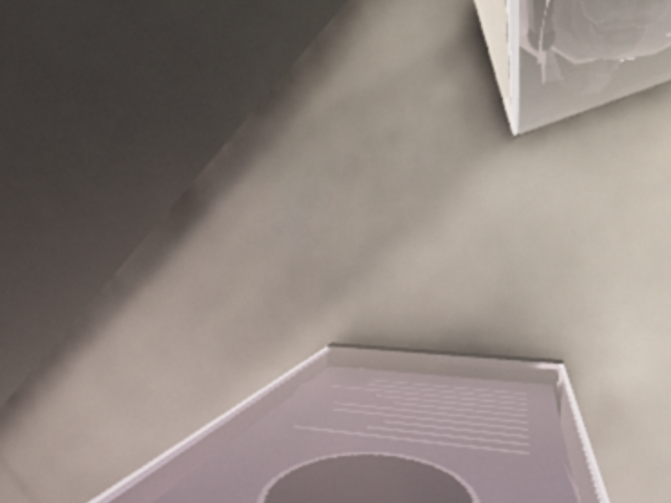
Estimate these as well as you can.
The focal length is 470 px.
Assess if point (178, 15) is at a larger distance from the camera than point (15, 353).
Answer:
No.
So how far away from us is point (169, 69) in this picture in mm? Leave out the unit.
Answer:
106
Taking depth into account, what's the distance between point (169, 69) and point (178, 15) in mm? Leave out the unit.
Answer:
12
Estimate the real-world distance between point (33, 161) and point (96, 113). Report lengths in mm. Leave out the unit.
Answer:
15
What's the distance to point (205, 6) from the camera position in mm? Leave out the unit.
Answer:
99
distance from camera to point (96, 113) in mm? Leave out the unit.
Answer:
103
